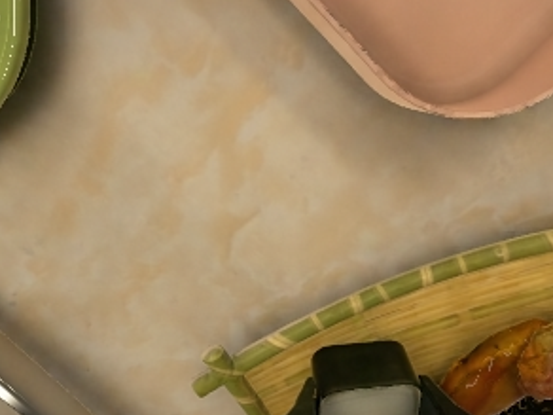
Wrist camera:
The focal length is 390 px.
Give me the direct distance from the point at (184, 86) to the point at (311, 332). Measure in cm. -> 10.3 centimeters
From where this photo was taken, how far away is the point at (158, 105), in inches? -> 6.2 inches
